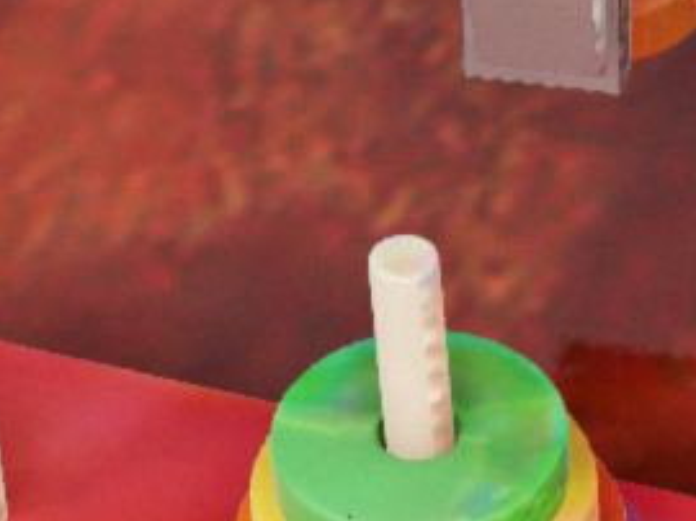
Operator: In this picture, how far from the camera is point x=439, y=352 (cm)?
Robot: 70
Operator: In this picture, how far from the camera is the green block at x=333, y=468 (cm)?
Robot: 71
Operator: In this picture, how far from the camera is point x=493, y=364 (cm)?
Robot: 72
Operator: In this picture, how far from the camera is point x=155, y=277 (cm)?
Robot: 80
